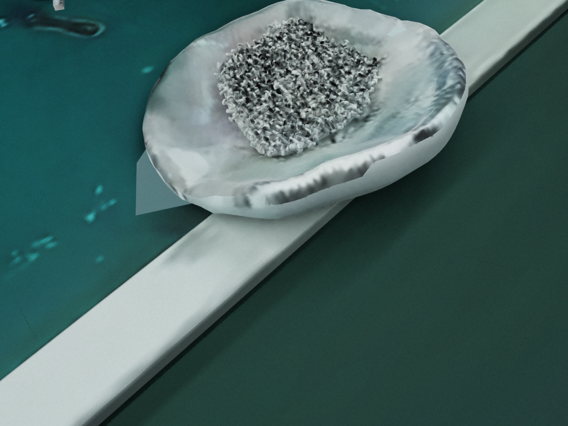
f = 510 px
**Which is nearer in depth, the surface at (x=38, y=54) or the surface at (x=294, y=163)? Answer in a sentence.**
Of the surface at (x=38, y=54) and the surface at (x=294, y=163), the lower depth value goes to the surface at (x=294, y=163).

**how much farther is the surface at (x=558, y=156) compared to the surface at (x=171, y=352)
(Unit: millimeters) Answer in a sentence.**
How much farther the surface at (x=558, y=156) is than the surface at (x=171, y=352) from the camera: 55 millimeters.

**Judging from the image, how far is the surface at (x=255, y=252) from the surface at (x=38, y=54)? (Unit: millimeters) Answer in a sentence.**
The surface at (x=38, y=54) lies at a distance from the surface at (x=255, y=252) of about 167 millimeters.

